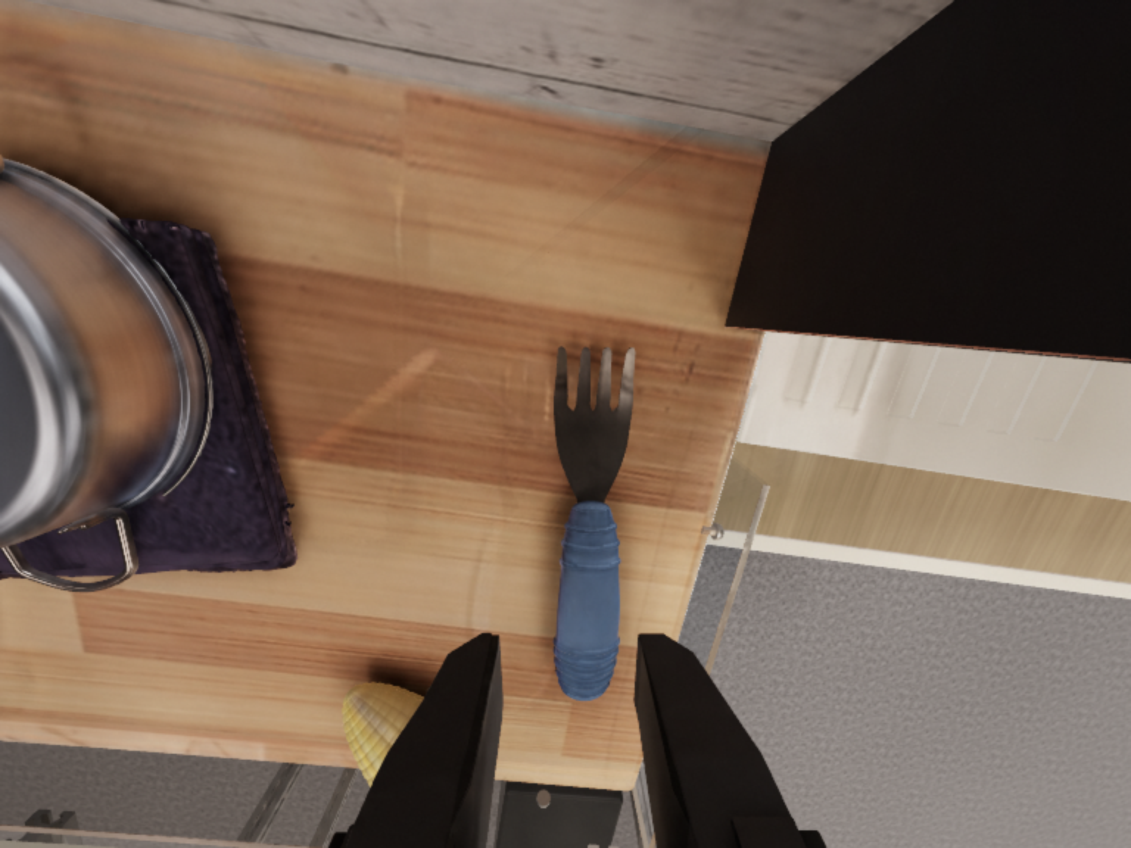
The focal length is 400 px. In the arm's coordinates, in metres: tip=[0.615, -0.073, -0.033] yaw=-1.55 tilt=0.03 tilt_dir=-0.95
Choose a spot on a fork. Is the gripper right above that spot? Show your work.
Fork: at (588, 611)
Going straight down, the gripper lands at: (566, 583)
Offset right in the image: about 0.007 m
Offset up in the image: about -0.009 m
Image right, in the arm's axes = (cos(yaw), sin(yaw)) = (cos(-1.55), sin(-1.55)) = (0.021, -1.000)
Image up, in the arm's axes = (-sin(yaw), cos(yaw)) = (1.000, 0.021)
Move = offset right * image right + offset up * image up = 0.007 * (0.021, -1.000) + (-0.009) * (1.000, 0.021) = (-0.009, -0.007) m
New position = tip + move = (0.615, -0.073) + (-0.009, -0.007) = (0.606, -0.080) m
Length of the move = sqrt((-0.009)^2 + (-0.007)^2) = 0.011 m
Lined up (within 0.02 m)? 0.011 < 0.02, so yes
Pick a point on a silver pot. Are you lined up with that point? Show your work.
Silver pot: at (118, 396)
Going straight down, the gripper lands at: (566, 583)
Offset right in the image: about -0.104 m
Offset up in the image: about 0.067 m
Image right, in the arm's axes = (cos(yaw), sin(yaw)) = (cos(-1.55), sin(-1.55)) = (0.021, -1.000)
Image up, in the arm's axes = (-sin(yaw), cos(yaw)) = (1.000, 0.021)
Move = offset right * image right + offset up * image up = -0.104 * (0.021, -1.000) + 0.067 * (1.000, 0.021) = (0.065, 0.105) m
New position = tip + move = (0.615, -0.073) + (0.065, 0.105) = (0.680, 0.032) m
Length of the move = sqrt(0.065^2 + 0.105^2) = 0.123 m
Lined up (within 0.02 m)? 0.123 >= 0.02, so no
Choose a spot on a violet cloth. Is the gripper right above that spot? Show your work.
Violet cloth: at (208, 510)
Going straight down, the gripper lands at: (566, 583)
Offset right in the image: about -0.108 m
Offset up in the image: about 0.028 m
Image right, in the arm's axes = (cos(yaw), sin(yaw)) = (cos(-1.55), sin(-1.55)) = (0.021, -1.000)
Image up, in the arm's axes = (-sin(yaw), cos(yaw)) = (1.000, 0.021)
Move = offset right * image right + offset up * image up = -0.108 * (0.021, -1.000) + 0.028 * (1.000, 0.021) = (0.026, 0.109) m
New position = tip + move = (0.615, -0.073) + (0.026, 0.109) = (0.641, 0.036) m
Length of the move = sqrt(0.026^2 + 0.109^2) = 0.112 m
Lined up (within 0.02 m)? 0.112 >= 0.02, so no
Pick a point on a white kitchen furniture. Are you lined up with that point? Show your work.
White kitchen furniture: at (1016, 579)
Going straight down, the gripper lands at: (566, 583)
Offset right in the image: about 0.332 m
Offset up in the image: about -0.101 m
Image right, in the arm's axes = (cos(yaw), sin(yaw)) = (cos(-1.55), sin(-1.55)) = (0.021, -1.000)
Image up, in the arm's axes = (-sin(yaw), cos(yaw)) = (1.000, 0.021)
Move = offset right * image right + offset up * image up = 0.332 * (0.021, -1.000) + (-0.101) * (1.000, 0.021) = (-0.094, -0.334) m
New position = tip + move = (0.615, -0.073) + (-0.094, -0.334) = (0.521, -0.407) m
Length of the move = sqrt((-0.094)^2 + (-0.334)^2) = 0.347 m
Lined up (within 0.02 m)? 0.347 >= 0.02, so no
